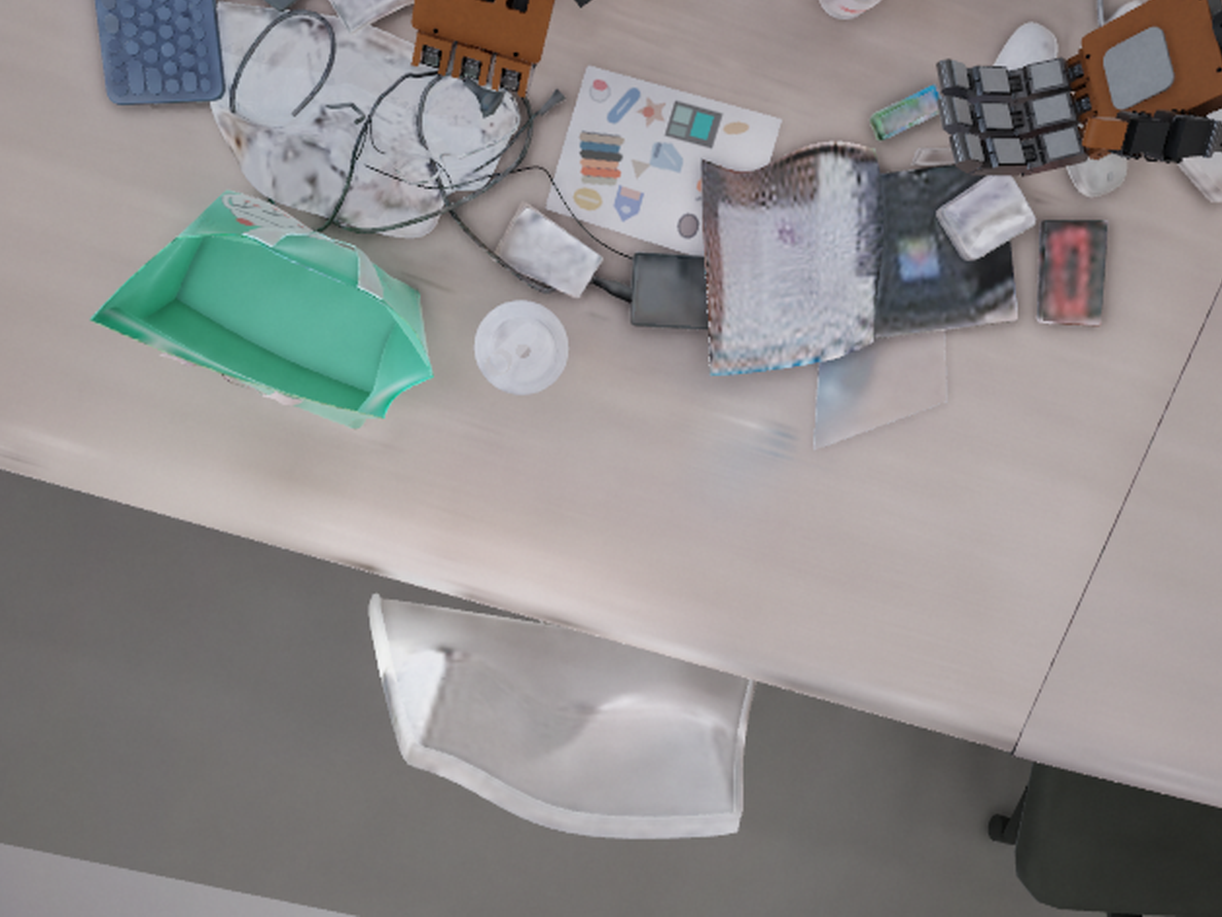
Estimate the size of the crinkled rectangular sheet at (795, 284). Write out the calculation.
Real size ≈ 23.8 cm
Edges: (789, 153), (800, 365)
Apparent size = sqrt((800 - 789)^2 + (365 - 153)^2) = 212 px
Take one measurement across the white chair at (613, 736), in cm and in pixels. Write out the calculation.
Real size ≈ 43.5 cm
Edges: (385, 699), (742, 757)
Apparent size = sqrt((742 - 385)^2 + (757 - 699)^2) = 362 px
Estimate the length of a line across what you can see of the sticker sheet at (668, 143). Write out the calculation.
Real size ≈ 16.8 cm
Edges: (641, 239), (684, 91)
Apparent size = sqrt((684 - 641)^2 + (239 - 91)^2) = 154 px
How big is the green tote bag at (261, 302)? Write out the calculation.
Real size ≈ 26.2 cm
Edges: (159, 251), (420, 382)
Apparent size = sqrt((420 - 159)^2 + (382 - 251)^2) = 292 px
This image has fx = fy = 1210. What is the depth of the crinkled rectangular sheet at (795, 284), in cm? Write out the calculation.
Depth = focal length * real size / apparent size = 1210 * 23.8 / 212 = 135.8 cm
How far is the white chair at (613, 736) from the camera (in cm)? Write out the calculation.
Depth = focal length * real size / apparent size = 1210 * 43.5 / 362 = 145.4 cm
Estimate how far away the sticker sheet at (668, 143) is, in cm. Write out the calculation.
Depth = focal length * real size / apparent size = 1210 * 16.8 / 154 = 132.0 cm
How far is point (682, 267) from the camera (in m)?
1.35
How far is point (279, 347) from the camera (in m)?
1.33
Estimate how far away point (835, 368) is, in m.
1.42
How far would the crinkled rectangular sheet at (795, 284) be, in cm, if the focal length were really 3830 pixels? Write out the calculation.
Depth = focal length * real size / apparent size = 3830 * 23.8 / 212 = 430.0 cm
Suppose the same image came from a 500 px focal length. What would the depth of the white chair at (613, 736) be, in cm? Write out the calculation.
Depth = focal length * real size / apparent size = 500 * 43.5 / 362 = 60.1 cm
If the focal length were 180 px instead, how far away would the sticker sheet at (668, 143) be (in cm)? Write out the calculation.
Depth = focal length * real size / apparent size = 180 * 16.8 / 154 = 19.6 cm
